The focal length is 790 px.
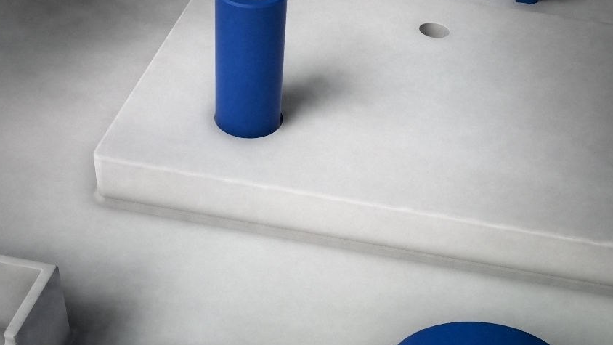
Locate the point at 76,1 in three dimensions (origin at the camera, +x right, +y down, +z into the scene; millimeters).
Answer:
(-77, -57, 264)

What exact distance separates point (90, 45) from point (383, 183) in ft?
0.369

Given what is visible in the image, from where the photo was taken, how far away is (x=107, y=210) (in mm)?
189

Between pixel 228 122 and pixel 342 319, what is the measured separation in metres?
0.055

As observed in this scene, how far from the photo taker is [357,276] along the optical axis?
0.584ft

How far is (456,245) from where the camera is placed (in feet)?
0.589

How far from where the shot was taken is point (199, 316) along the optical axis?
0.166 metres

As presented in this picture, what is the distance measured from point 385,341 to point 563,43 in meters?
0.121

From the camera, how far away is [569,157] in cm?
19.4

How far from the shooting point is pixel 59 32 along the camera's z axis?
248 mm

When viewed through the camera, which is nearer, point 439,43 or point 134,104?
point 134,104

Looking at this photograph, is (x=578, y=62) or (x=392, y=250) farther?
(x=578, y=62)

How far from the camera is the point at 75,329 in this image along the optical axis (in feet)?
0.530

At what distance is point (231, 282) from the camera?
17.4cm

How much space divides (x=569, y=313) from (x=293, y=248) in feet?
0.206

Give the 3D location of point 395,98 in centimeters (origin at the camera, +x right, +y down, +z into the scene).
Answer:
(2.4, -2.0, 20.9)

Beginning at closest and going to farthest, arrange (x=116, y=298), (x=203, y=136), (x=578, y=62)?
1. (x=116, y=298)
2. (x=203, y=136)
3. (x=578, y=62)
